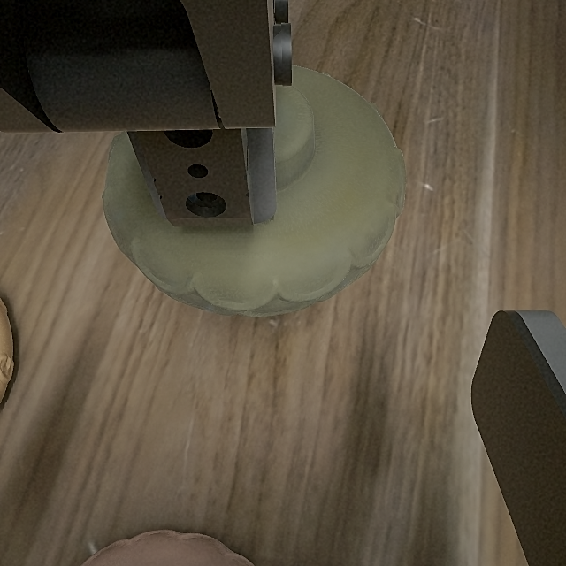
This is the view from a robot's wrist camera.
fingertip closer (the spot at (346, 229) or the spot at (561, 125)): spot at (346, 229)
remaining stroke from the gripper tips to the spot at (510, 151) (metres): 0.161
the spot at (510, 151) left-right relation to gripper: right
